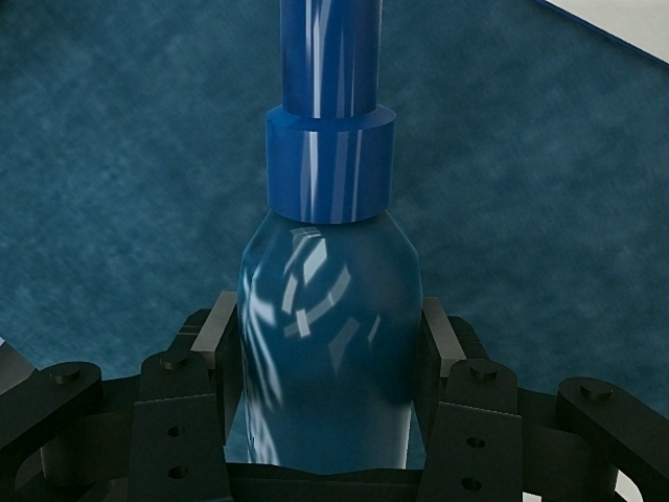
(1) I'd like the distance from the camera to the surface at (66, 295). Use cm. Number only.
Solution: 23.6
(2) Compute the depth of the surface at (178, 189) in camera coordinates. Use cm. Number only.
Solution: 21.3
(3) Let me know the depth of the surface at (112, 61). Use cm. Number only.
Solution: 19.2
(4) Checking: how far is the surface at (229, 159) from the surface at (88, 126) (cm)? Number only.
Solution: 5.0
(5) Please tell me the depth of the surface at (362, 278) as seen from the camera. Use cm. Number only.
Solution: 11.6
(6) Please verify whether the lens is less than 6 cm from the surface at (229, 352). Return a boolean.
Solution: False
